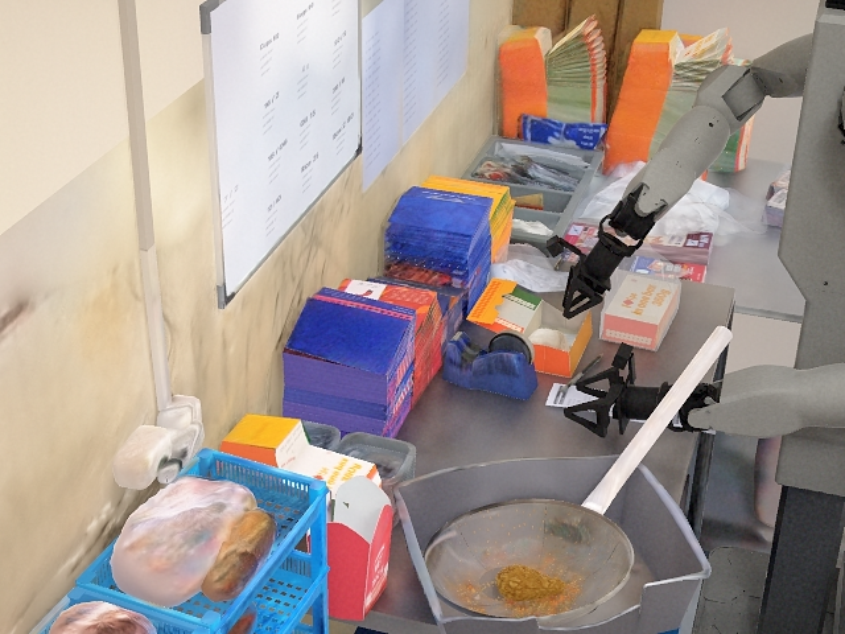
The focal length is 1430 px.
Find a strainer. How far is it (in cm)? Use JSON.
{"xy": [485, 546], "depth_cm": 214.3}
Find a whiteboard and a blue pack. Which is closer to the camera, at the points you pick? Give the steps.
Whiteboard: pixel (259, 130), depth ≈ 208.7 cm
Blue pack: pixel (543, 131), depth ≈ 345.4 cm
Compare the depths: 208.7 < 345.4
Closer to the camera: whiteboard
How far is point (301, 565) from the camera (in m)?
1.966
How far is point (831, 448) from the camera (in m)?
2.563
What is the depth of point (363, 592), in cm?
200.9
